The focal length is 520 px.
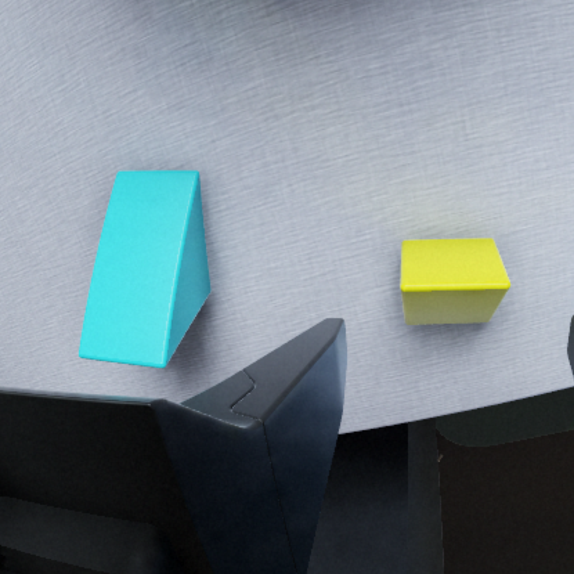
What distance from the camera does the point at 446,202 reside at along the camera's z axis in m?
0.139

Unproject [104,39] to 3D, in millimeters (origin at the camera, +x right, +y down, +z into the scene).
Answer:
(-57, -72, 136)

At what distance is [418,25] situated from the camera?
11.8 centimetres

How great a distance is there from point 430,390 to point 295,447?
109 millimetres

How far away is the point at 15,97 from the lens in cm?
15.1

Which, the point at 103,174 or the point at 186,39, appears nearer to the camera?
the point at 186,39

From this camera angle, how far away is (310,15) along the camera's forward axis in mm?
123

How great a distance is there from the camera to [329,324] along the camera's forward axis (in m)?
0.105

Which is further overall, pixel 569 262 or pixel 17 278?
pixel 17 278

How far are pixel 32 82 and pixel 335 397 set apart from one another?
13.7cm

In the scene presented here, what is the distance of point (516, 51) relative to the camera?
115mm

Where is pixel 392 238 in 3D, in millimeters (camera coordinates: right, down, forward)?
(30, -14, 148)

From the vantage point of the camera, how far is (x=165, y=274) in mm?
141

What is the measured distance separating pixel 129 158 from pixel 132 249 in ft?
0.098

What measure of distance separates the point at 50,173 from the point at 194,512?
14.8 centimetres

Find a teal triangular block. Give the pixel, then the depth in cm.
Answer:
(161,239), 14.5 cm

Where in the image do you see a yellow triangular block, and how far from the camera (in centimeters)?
(464, 282), 11.9 centimeters

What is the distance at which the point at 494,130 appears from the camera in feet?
0.415
